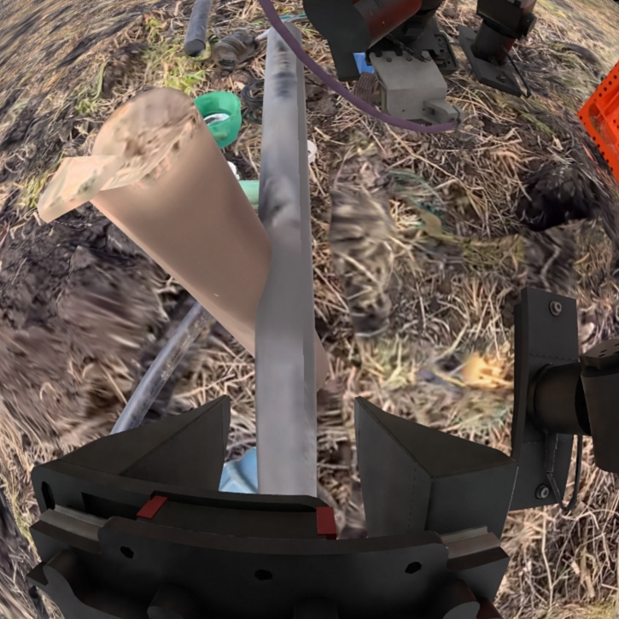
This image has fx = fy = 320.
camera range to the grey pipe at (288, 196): 5.7 inches
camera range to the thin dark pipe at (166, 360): 9.0 inches
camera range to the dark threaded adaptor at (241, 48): 13.6 inches
